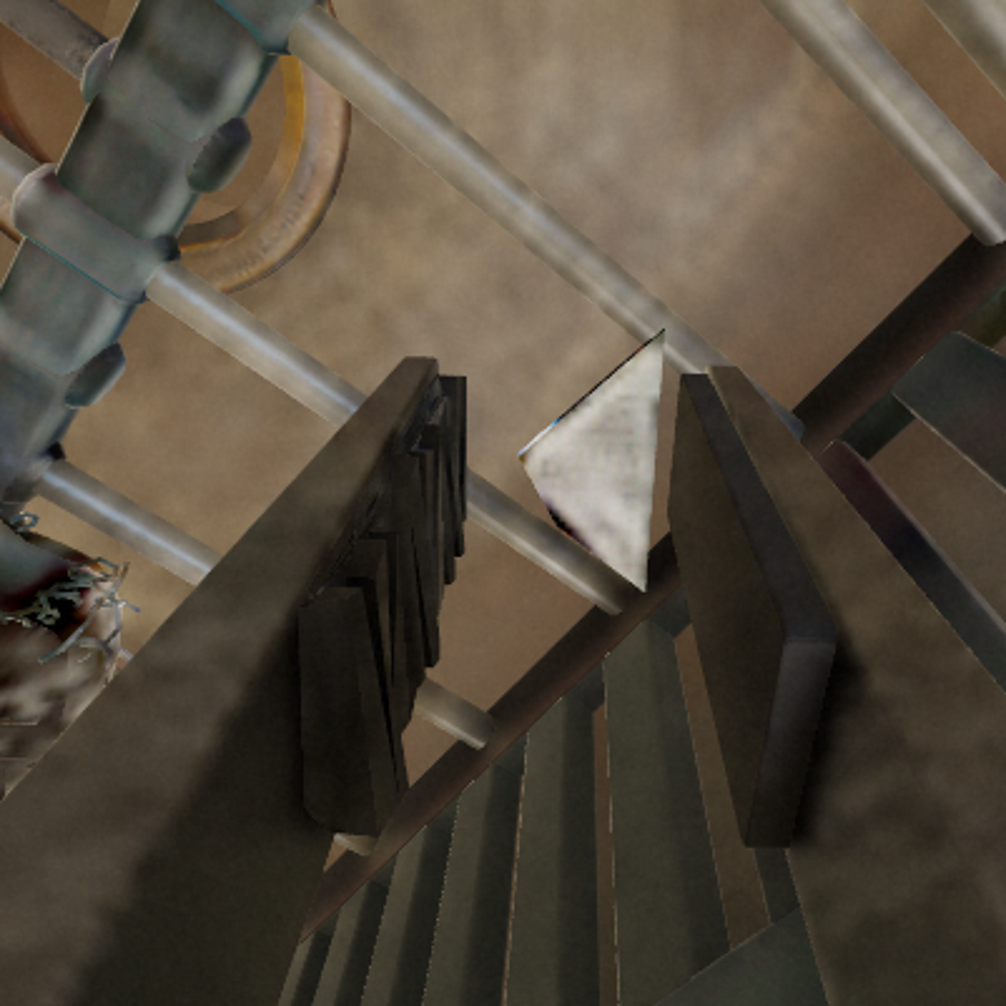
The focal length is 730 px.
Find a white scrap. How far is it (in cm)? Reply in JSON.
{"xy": [598, 500], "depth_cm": 10.2}
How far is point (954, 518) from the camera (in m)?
0.102
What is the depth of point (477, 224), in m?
0.192
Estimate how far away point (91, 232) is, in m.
0.085
